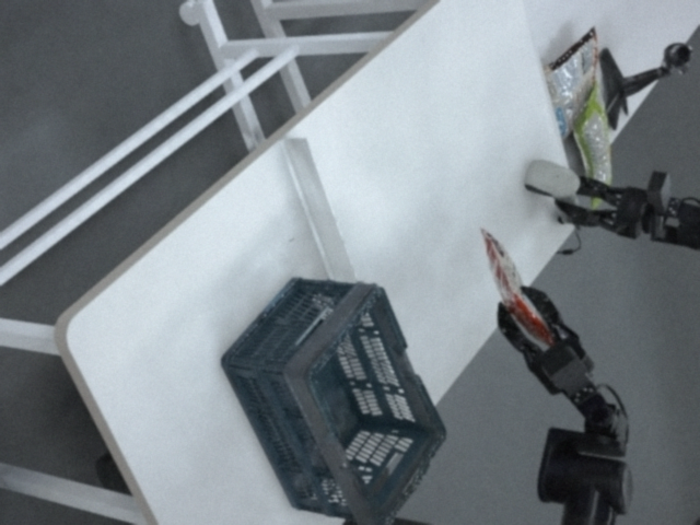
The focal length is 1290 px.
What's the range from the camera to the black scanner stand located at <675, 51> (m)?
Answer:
2.72 metres
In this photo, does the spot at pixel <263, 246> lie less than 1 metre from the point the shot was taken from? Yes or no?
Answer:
no
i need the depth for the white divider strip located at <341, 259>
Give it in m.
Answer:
1.97 metres
